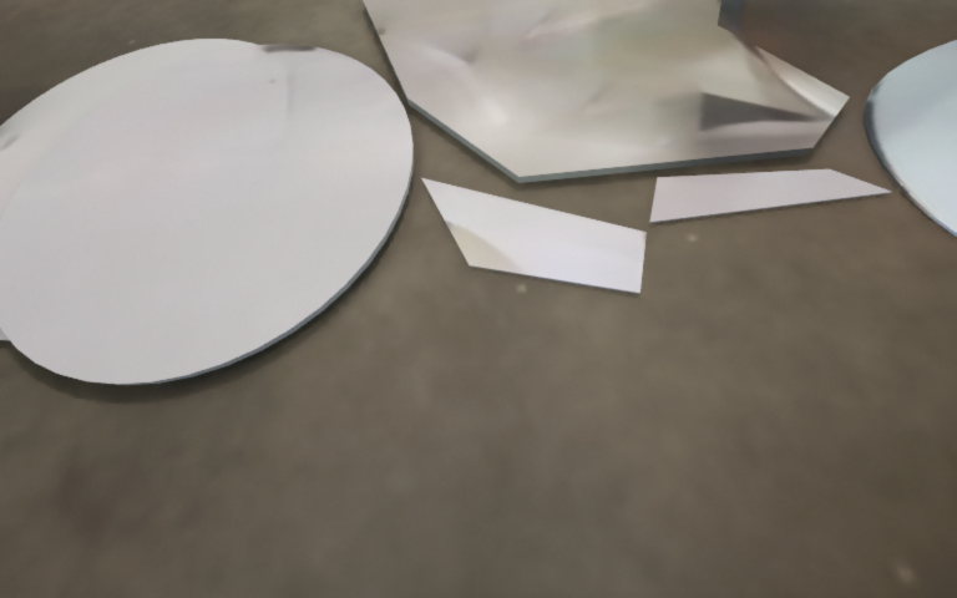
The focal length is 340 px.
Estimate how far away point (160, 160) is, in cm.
17.4
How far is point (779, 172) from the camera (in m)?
0.149
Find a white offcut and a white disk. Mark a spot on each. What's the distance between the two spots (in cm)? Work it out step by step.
White offcut: pixel (679, 191), depth ≈ 14.9 cm
White disk: pixel (252, 219), depth ≈ 15.4 cm
Gap across the image ≈ 19.1 cm
Depth gap = 15.4 − 14.9 = 0.5 cm
Distance = √(gap across the image² + depth gap²) = √(19.1² + 0.5²) = 19.1 cm
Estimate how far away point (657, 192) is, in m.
0.149
